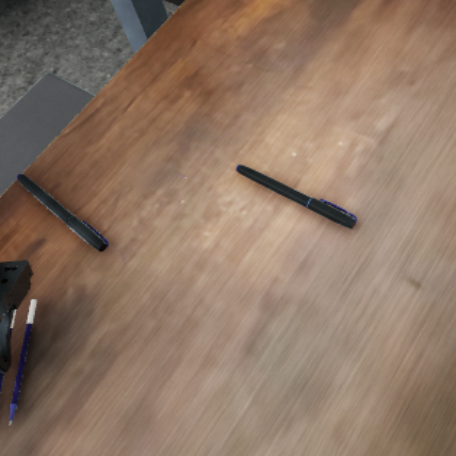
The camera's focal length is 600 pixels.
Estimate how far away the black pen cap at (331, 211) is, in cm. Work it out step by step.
Physical size ≈ 5.5 cm
Endpoints: (309, 200), (355, 223)
Apparent size = √((355 - 309)² + (223 - 200)²) = 51 px
Depth = focal length × physical size / apparent size = 600 × 5.5 / 51 = 64.7 cm
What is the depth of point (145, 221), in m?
0.66
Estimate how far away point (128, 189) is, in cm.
67.6
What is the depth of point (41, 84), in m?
1.15
